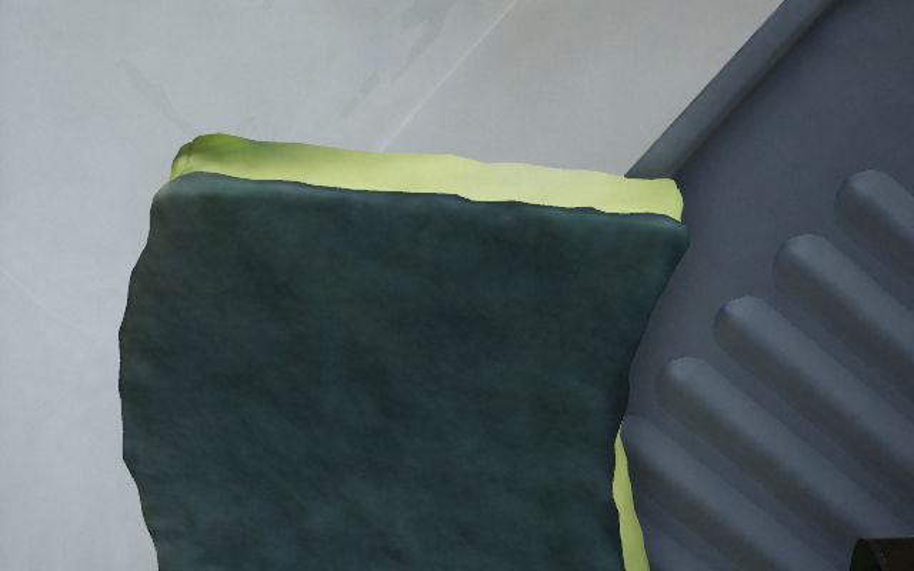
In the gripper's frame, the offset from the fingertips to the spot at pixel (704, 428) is 4 centimetres right, 2 centimetres down and 5 centimetres forward.
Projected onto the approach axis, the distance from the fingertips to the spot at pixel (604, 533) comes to 2 centimetres.
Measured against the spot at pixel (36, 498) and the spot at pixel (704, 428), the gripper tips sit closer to the spot at pixel (704, 428).
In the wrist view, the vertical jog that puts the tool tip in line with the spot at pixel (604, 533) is 2 centimetres down.
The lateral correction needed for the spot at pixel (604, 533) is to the right.
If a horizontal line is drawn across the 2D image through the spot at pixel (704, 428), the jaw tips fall below it.
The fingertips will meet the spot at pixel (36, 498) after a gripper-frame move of 12 centimetres left, 12 centimetres down and 17 centimetres forward.
